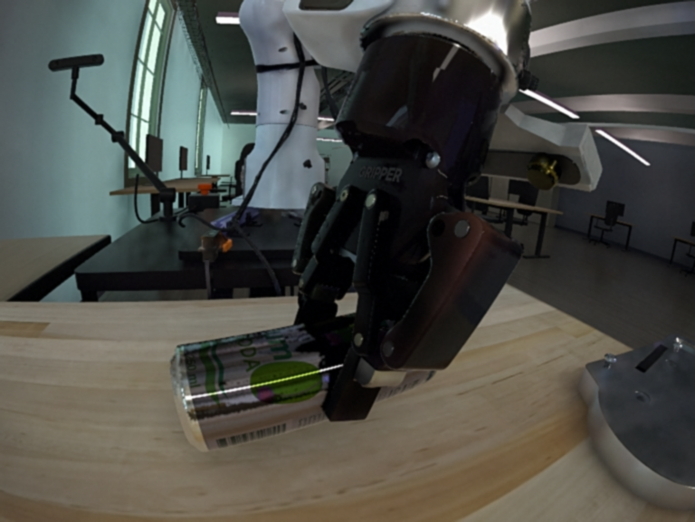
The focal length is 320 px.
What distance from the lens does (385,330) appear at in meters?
0.121

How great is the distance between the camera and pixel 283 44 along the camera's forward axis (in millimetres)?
414

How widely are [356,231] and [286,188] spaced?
37.8cm

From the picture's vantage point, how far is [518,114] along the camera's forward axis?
0.477 ft

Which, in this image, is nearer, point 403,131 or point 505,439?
point 403,131

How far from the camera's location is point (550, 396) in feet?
0.646

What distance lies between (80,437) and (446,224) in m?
0.221

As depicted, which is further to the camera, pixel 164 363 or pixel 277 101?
pixel 277 101

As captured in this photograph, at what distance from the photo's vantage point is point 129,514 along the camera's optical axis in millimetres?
89

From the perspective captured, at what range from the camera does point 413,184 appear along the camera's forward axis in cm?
12.2

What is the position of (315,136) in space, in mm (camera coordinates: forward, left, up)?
(519, 55, 214)

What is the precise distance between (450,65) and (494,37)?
2.6cm

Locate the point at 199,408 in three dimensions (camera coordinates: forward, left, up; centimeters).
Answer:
(10.9, 5.9, -5.9)

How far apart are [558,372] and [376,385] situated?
0.211 metres

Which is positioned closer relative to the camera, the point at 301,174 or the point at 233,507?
the point at 233,507

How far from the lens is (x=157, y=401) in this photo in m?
0.169

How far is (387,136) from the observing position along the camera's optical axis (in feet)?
0.385
